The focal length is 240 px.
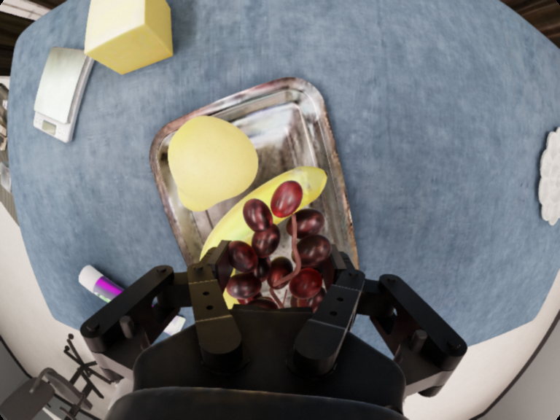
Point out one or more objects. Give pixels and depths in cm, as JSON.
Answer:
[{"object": "red grapes", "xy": [313, 250], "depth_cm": 12.6}, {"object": "kitchen scale", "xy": [62, 114], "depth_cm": 19.8}, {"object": "yellow pear", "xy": [231, 158], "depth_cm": 16.8}]

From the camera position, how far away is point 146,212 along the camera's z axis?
0.825 ft

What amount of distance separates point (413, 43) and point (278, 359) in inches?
11.86

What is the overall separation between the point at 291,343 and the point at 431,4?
35.7 centimetres

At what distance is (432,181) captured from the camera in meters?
0.23

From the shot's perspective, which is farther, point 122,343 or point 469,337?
point 469,337

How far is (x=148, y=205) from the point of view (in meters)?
0.25

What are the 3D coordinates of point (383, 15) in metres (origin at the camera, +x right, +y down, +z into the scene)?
(0.112, -0.212, 0.183)

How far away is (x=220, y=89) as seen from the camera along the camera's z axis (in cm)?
21.3

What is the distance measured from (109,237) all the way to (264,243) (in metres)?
0.25

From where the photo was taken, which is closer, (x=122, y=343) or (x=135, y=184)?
(x=122, y=343)

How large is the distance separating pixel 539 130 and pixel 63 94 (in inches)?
27.18

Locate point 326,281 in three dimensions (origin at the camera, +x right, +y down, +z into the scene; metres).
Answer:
(0.028, 0.043, 0.137)

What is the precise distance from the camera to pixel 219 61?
0.670 feet

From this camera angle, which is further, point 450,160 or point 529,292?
point 529,292

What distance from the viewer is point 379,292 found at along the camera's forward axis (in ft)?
0.33

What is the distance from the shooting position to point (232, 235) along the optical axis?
0.22 m

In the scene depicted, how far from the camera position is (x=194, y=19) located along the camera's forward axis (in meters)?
0.19
